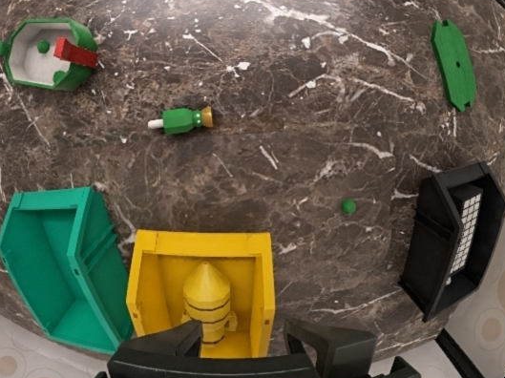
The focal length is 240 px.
delta to the green storage bin located at (82, 275) (gripper frame) ... Left 127 mm, up 17 mm and forward 26 mm
the green box located at (78, 52) distance from fingertips ... 241 mm
alignment offset from the gripper's centerline to the board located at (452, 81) ... Right 259 mm and up 205 mm
delta to the black storage bin located at (426, 254) (gripper frame) ... Right 225 mm, up 4 mm and forward 75 mm
fingertip-to-yellow container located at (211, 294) distance ... 75 mm
jaw tip to point (252, 295) distance ... 128 mm
fingertips to the board along approach axis ... 35 mm
